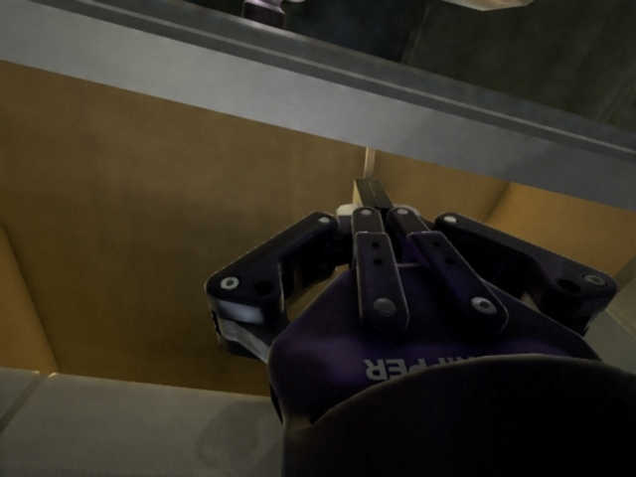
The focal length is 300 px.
Camera-wise, the spot at [228, 451] or the spot at [348, 144], which is closer?
the spot at [228, 451]
How far from the camera would you say the spot at [425, 140] is?
approx. 0.075 m
How much more distant from the viewpoint is the spot at [461, 209] than the spot at [237, 133]?
approx. 0.033 m
How far apart, point to point, are the spot at [228, 451] and the spot at [330, 75]?
approx. 0.119 m
depth from camera for the spot at [272, 414]
approx. 0.116 m
What's the 3D distance the spot at [272, 414] to the spot at [461, 209]?
approx. 0.181 m
Where along the depth axis is the spot at [330, 75], counting from the camera?
approx. 0.068 m
